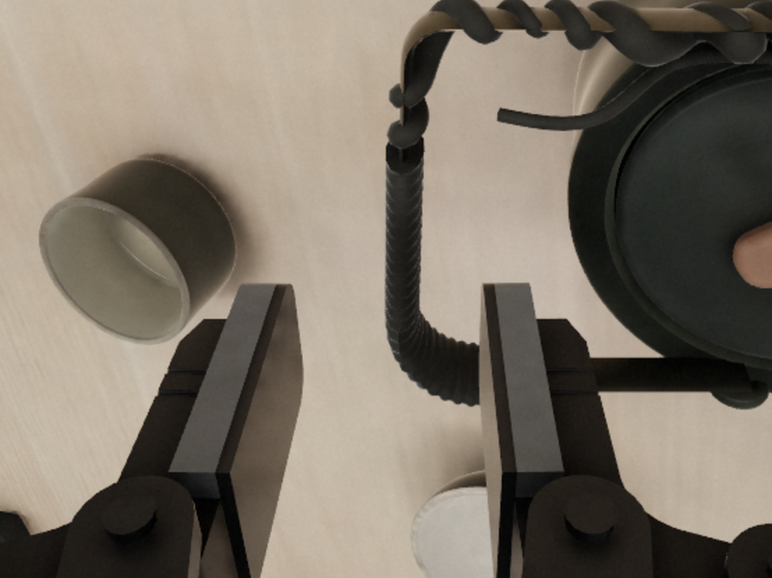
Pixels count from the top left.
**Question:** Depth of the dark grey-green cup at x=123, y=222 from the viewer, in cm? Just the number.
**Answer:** 30.3

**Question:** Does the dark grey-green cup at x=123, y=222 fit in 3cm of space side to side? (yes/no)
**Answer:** no

